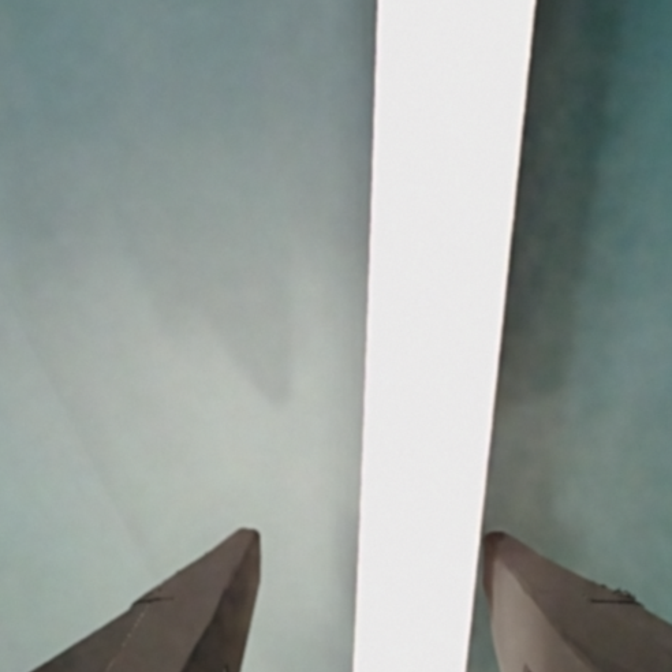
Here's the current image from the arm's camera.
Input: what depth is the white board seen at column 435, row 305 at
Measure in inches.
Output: roughly 4.3 inches
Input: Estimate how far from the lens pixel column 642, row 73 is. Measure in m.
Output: roughly 0.142 meters
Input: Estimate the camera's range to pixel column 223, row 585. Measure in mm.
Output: roughly 116 millimeters
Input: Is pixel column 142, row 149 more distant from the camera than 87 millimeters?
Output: yes
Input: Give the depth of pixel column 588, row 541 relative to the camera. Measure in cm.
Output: roughly 18.2 centimeters
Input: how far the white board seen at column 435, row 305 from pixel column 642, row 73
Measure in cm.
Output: roughly 6.2 centimeters
